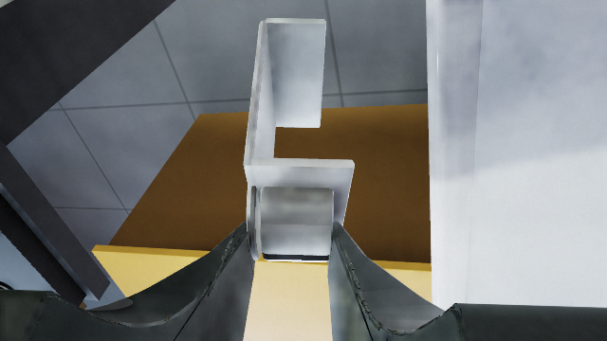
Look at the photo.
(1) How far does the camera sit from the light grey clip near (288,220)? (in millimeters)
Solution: roughly 131 mm
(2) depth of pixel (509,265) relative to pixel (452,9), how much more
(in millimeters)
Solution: roughly 55 mm
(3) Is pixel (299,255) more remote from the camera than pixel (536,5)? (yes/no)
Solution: yes
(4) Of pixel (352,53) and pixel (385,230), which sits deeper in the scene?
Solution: pixel (352,53)
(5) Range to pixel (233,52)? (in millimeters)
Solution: roughly 1617 mm
